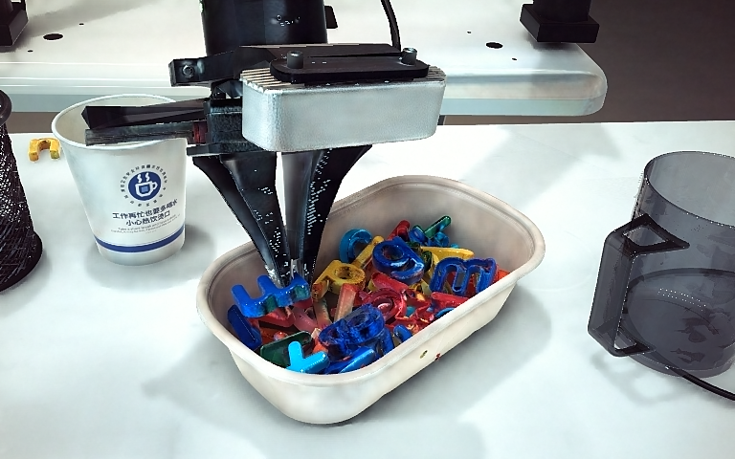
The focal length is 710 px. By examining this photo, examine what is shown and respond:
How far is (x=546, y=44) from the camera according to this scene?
31.31 inches

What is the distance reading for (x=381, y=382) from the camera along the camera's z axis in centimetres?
32.6

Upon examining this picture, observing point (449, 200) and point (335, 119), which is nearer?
point (335, 119)

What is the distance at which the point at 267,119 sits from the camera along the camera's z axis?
0.236 m

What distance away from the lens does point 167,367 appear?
0.359 m

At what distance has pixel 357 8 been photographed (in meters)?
0.868

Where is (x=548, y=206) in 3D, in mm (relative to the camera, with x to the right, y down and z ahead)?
(131, -17, 508)

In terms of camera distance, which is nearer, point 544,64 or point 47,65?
point 47,65

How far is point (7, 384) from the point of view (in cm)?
34.5

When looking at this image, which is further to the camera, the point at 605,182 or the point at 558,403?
the point at 605,182

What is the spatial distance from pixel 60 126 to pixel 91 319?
0.111m

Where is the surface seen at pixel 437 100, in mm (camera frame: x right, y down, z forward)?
(26, -48, 260)

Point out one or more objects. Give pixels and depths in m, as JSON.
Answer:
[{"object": "blue letter", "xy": [284, 295], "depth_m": 0.326}, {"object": "red letter", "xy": [428, 304], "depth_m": 0.362}]

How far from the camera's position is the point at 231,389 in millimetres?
349

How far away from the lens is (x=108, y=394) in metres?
0.343

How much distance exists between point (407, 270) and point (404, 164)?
0.182 meters

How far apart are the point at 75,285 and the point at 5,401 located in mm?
88

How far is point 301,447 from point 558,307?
0.177 metres
